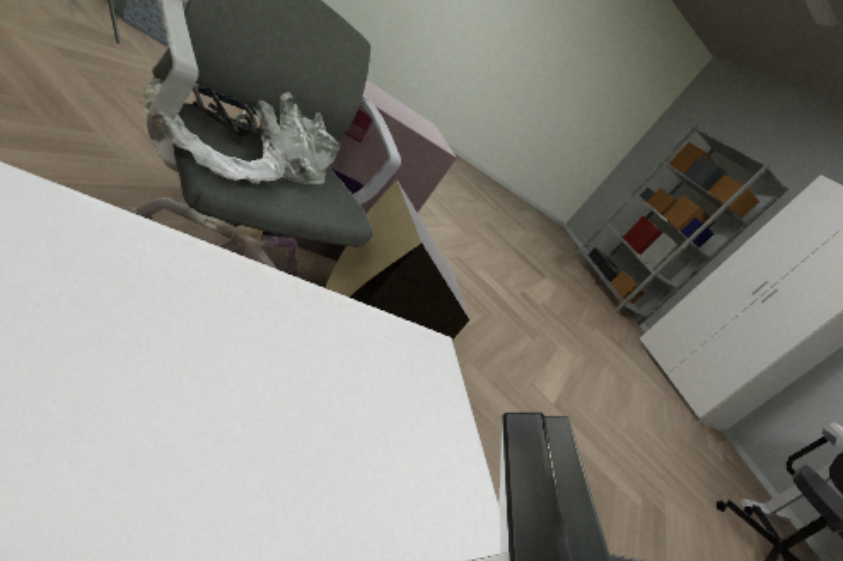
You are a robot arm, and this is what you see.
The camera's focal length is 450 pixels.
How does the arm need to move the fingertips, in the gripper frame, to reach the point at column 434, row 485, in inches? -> The point at column 434, row 485 is 1.7 inches left, 8.0 inches down and 7.5 inches forward.
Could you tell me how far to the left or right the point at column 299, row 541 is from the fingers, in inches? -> It's 4.3 inches left.
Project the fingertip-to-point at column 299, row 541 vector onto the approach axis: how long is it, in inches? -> Close to 4.3 inches.
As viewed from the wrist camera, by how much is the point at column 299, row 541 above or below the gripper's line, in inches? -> 6.4 inches down relative to the gripper axis.
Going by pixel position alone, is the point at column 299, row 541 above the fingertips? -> No.
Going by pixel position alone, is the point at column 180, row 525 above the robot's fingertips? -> No.
